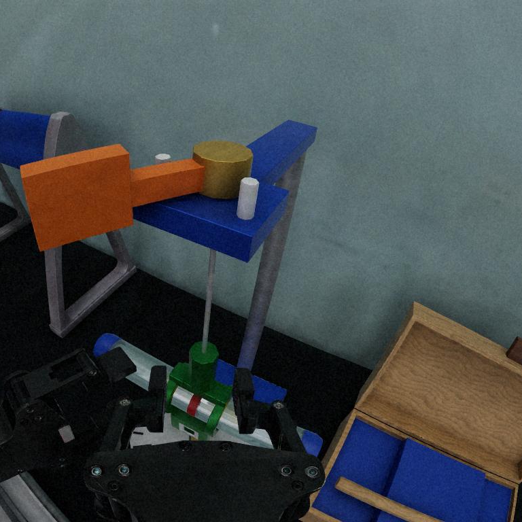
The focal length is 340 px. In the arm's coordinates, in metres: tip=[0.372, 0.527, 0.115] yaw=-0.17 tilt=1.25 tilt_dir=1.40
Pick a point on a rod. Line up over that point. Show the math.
Rod: at (342, 486)
Where the gripper would land: (194, 457)
Offset right in the image ≈ 0.131 m
Offset up in the image ≈ -0.035 m
Image right, in the arm's axes = (cos(yaw), sin(yaw)) = (cos(-0.17), sin(-0.17)) = (0.986, -0.169)
Image up, in the arm's axes = (-sin(yaw), cos(yaw)) = (0.169, 0.986)
Move = offset right × image right + offset up × image up = 0.131 × (0.986, -0.169) + (-0.035) × (0.169, 0.986) = (0.123, -0.057) m
Target = tip + move = (0.372, 0.527) + (0.123, -0.057) = (0.495, 0.470) m
Length of the move = √(0.123² + (-0.057)²) = 0.136 m
Already lined up (within 0.02 m)? 0.136 ≥ 0.02, so no
